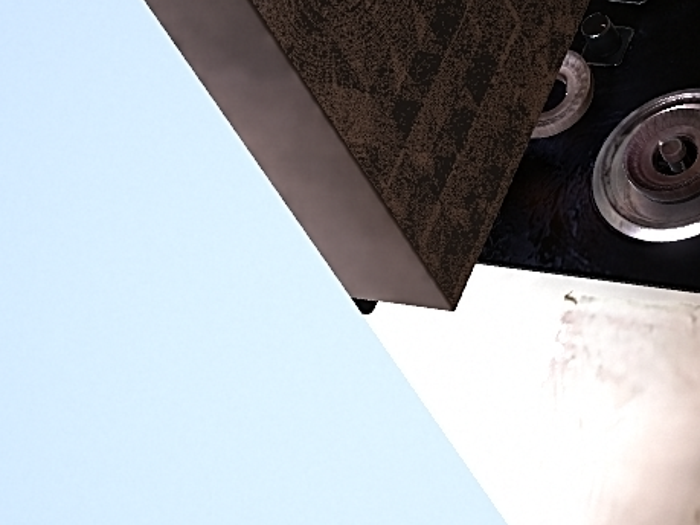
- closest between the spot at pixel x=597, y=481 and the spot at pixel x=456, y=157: the spot at pixel x=456, y=157
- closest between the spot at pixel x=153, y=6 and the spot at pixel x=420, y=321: the spot at pixel x=153, y=6
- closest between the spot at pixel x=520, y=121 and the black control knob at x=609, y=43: the spot at pixel x=520, y=121
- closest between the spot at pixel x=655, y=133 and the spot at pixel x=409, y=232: the spot at pixel x=409, y=232
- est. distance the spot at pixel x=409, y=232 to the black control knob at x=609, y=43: 3.6 feet
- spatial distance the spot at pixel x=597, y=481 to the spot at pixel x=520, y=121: 2.6 feet
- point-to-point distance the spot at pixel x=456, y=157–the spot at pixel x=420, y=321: 3.0 feet
